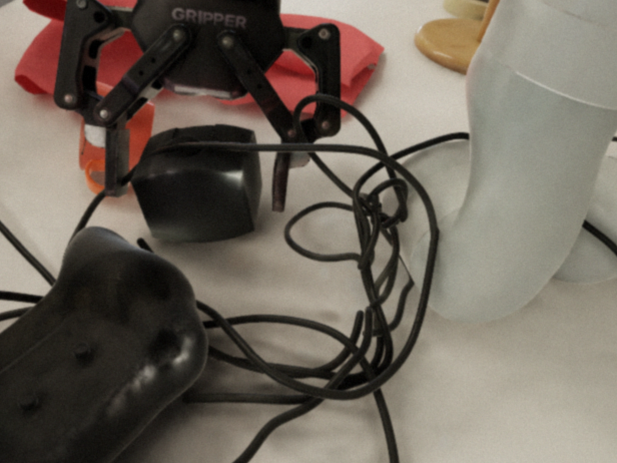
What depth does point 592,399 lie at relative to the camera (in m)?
0.25

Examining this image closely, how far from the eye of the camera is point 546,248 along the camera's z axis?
0.784 ft

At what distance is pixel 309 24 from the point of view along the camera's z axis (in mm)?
515

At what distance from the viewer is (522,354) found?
265mm

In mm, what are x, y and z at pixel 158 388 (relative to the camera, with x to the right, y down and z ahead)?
(-55, 57, 186)

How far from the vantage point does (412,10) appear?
69.0 cm

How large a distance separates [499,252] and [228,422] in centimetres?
14.4

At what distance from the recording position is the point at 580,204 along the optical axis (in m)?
0.23

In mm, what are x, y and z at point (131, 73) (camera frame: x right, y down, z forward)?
(-91, -81, 261)

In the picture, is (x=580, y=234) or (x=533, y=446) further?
(x=580, y=234)

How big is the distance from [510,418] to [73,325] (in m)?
0.20

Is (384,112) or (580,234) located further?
(384,112)

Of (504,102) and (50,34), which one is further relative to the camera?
(50,34)

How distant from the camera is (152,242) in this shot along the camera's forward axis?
0.30 metres

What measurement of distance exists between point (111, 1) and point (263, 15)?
247 mm

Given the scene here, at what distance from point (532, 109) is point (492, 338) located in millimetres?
125

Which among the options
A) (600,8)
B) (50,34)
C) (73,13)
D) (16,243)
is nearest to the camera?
(600,8)

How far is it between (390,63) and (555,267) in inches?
13.85

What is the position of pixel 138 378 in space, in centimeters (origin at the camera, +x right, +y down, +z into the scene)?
(-6.0, 5.2, 18.0)

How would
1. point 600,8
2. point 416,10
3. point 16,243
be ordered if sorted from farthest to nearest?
1. point 416,10
2. point 16,243
3. point 600,8

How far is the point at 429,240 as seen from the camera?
0.842 ft

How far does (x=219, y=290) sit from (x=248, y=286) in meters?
0.02

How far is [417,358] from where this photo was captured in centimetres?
25.6
